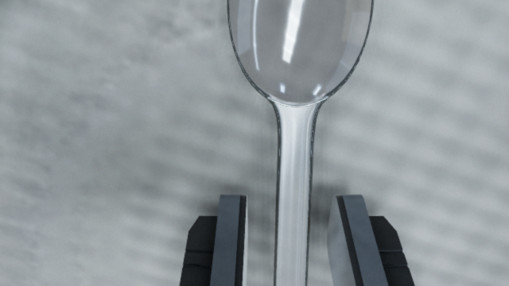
The spot at x=245, y=73 is positioned to the gripper's left.
Centering the tool tip on the spot at x=327, y=233 calls for a sideways translation of 1 centimeter to the right.
The image puts the transparent spoon at pixel x=292, y=44 at a depth of 11 centimeters.
The camera depth at the spot at x=327, y=233 is 13 centimeters.
